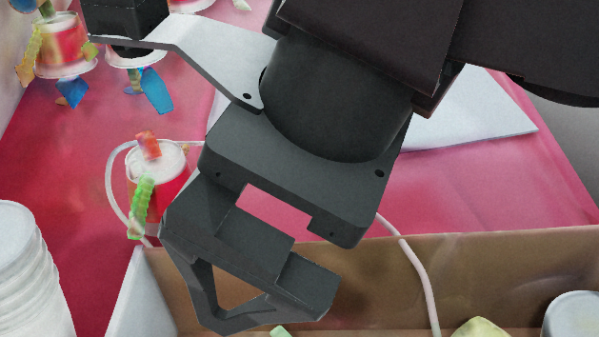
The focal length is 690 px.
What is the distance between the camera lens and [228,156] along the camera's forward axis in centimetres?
23.5

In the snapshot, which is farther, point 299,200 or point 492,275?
point 492,275

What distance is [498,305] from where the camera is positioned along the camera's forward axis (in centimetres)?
53.9

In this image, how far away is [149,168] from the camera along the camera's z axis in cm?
63.6

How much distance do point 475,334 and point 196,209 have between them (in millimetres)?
315

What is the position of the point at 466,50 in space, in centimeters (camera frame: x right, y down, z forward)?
(5.0, -3.5, 20.7)

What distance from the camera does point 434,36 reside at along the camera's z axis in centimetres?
19.8

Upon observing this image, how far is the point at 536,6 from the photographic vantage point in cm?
19.2

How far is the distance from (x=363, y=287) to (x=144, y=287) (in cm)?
16.9

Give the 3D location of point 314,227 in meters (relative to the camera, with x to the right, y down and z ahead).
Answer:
(0.005, 0.020, 0.240)

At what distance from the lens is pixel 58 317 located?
0.477 m

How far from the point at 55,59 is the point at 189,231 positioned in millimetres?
660

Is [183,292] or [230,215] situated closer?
[230,215]

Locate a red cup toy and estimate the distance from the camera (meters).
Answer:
(66, 54), 0.827 meters

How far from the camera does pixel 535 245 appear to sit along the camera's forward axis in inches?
20.10

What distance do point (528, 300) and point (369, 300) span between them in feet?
0.405

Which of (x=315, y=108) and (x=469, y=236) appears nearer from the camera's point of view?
(x=315, y=108)

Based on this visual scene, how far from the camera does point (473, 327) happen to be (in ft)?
1.615
